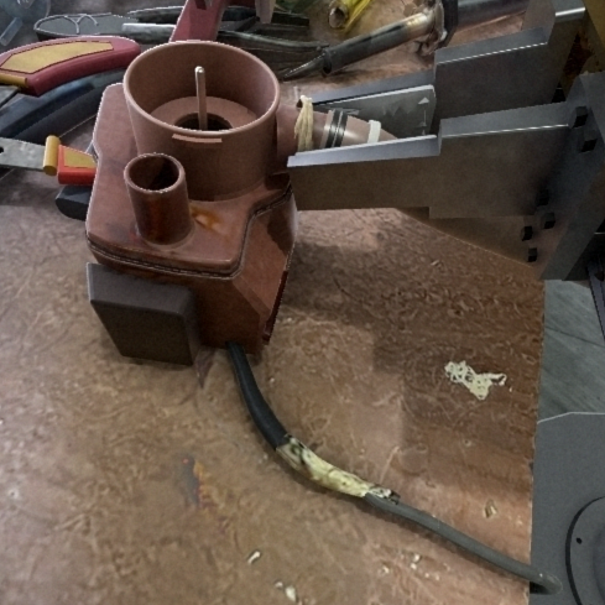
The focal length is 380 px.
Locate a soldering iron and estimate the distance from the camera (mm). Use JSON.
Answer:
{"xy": [427, 9], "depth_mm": 282}

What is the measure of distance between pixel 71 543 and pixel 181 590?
38mm

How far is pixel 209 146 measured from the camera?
0.349 ft

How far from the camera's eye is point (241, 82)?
0.14 m

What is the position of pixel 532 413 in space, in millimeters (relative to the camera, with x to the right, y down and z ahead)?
(93, 48, 160)

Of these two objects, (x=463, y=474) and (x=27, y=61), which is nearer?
(x=463, y=474)

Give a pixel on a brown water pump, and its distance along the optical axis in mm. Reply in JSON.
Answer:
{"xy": [204, 261], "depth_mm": 110}

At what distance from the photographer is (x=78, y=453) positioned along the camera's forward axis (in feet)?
0.39

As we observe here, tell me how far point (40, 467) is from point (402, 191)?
0.14 m

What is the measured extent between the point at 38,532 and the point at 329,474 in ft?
0.31

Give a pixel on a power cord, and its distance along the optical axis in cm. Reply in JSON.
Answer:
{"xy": [295, 454], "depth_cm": 12.0}

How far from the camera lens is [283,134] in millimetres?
118

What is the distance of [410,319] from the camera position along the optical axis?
176mm

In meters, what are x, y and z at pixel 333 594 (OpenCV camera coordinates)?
(0.010, 0.094, 0.110)

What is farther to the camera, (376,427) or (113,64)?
(113,64)

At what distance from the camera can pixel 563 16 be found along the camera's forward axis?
0.368 ft

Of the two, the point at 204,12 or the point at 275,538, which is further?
the point at 204,12

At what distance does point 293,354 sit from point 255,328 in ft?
0.09

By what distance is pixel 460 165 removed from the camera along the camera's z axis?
0.11 metres

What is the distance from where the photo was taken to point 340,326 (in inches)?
6.60
